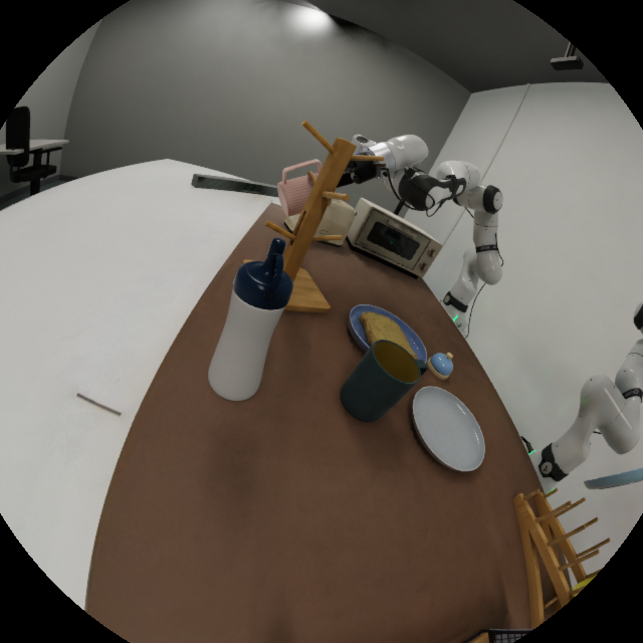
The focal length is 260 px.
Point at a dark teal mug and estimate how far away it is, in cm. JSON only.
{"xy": [358, 396], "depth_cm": 33.6}
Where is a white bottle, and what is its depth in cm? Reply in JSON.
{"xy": [238, 364], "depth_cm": 26.0}
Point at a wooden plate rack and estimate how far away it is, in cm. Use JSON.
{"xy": [520, 502], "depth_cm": 29.3}
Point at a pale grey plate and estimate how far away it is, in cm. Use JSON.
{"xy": [446, 426], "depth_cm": 40.9}
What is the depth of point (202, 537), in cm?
15.9
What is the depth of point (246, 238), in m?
0.68
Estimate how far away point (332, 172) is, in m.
0.40
